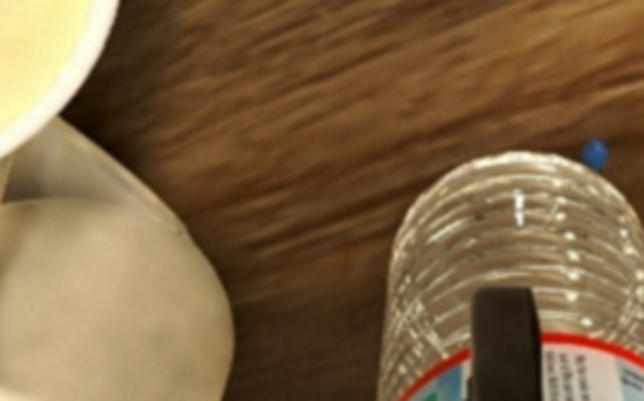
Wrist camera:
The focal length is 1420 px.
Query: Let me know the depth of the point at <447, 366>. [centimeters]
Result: 24.8 cm
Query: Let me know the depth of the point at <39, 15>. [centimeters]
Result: 27.3 cm
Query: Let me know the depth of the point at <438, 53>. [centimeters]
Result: 33.2 cm
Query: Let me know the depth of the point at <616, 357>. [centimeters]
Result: 24.3 cm
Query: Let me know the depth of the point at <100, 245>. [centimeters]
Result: 32.8 cm
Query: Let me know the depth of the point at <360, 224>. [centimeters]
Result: 35.0 cm
